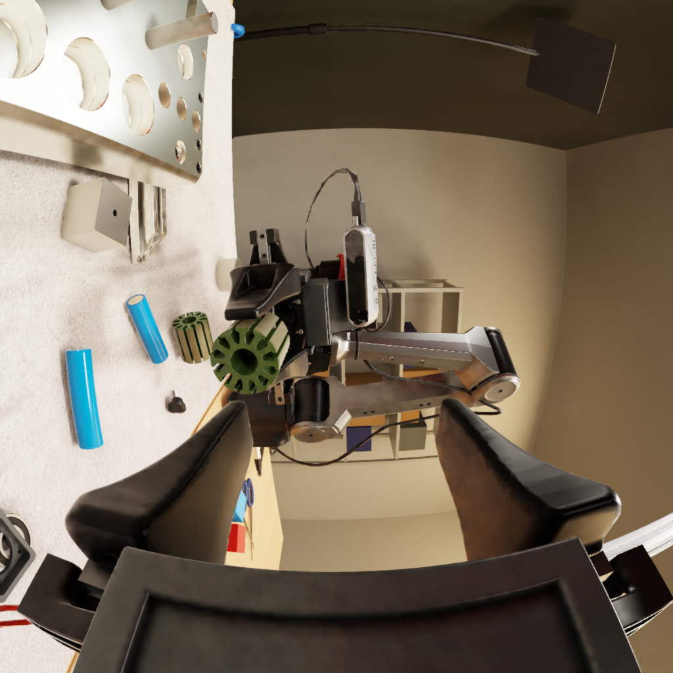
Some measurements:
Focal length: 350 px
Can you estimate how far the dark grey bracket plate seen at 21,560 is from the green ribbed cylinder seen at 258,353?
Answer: About 17.8 cm.
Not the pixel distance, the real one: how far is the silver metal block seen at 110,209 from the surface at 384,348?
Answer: About 32.3 cm.
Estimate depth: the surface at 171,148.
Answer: About 20.2 cm.
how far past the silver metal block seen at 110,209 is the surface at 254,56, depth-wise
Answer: About 96.9 cm.
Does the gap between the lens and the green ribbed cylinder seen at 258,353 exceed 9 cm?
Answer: Yes.
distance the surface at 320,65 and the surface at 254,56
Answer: About 32.4 cm.
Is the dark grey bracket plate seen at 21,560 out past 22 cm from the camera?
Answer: No.
